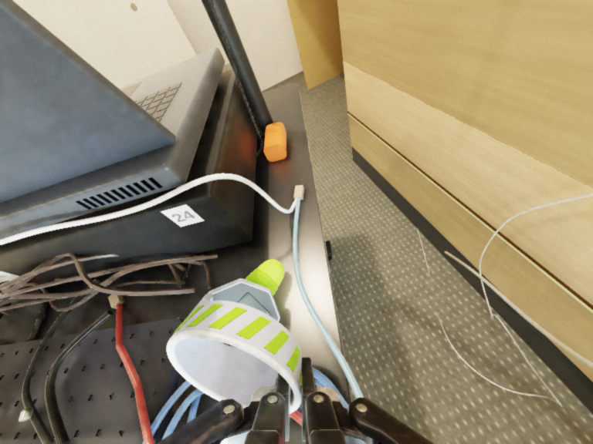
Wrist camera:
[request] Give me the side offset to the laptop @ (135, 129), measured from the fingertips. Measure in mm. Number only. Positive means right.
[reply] -127
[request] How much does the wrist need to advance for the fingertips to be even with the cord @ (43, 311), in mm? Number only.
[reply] 166
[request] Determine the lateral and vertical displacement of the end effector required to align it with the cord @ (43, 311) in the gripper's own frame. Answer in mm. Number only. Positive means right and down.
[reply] (-363, 11)
